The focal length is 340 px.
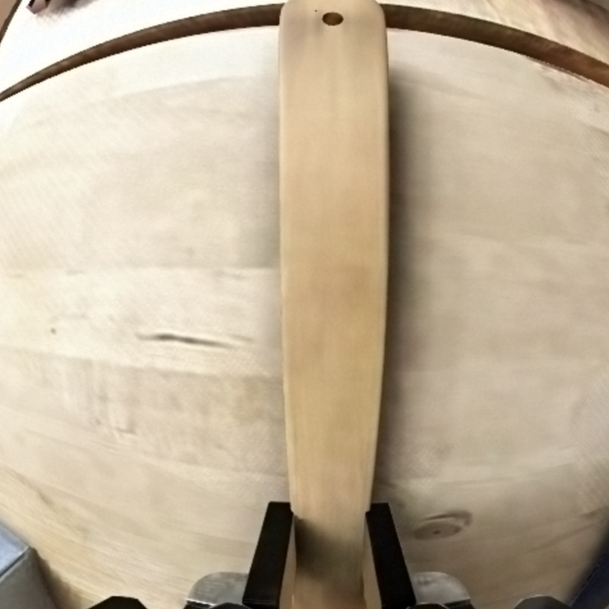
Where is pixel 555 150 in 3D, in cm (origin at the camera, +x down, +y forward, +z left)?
(-5.6, 8.9, -8.9)

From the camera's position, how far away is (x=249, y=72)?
0.317 ft

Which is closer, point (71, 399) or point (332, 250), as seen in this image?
point (332, 250)

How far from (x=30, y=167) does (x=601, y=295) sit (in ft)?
0.771

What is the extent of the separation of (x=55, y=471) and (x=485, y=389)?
7.02 inches

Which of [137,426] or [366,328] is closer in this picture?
[366,328]

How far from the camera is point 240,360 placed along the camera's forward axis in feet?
0.333

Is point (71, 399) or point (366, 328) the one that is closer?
point (366, 328)

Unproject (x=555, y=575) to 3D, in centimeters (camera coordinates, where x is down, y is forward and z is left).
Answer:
(13.6, 9.6, -12.2)

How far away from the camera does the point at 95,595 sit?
117 mm

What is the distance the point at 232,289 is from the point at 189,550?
108mm

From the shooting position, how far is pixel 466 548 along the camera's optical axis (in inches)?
3.90

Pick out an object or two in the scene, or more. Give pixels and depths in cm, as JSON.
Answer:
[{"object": "wooden spatula", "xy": [328, 344], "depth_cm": 7.3}]

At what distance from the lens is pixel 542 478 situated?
95mm

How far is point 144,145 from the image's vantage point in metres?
0.101

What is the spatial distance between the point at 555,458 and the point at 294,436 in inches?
4.06

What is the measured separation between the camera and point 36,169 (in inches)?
4.15

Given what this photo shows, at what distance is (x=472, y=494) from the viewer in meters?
0.098
